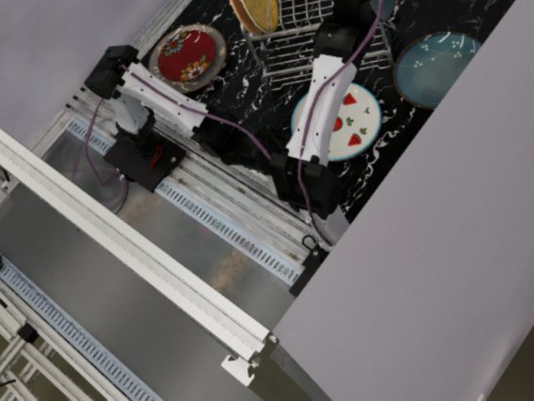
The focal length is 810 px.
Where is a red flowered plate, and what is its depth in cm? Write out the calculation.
Position in the image: (178, 68)
Edge pixels: (158, 70), (214, 42)
Size in the image = sqrt((214 - 158)**2 + (70 - 42)**2) = 63 px
Actual size ~ 16.1 cm
Distance from the camera = focal length * actual size / size in the image = 810 * 16.1 / 63 = 207.0 cm
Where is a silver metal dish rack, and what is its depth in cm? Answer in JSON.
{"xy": [264, 60], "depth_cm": 191.7}
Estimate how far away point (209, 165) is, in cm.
191.4
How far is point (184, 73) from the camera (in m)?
2.063
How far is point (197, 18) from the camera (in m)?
2.173
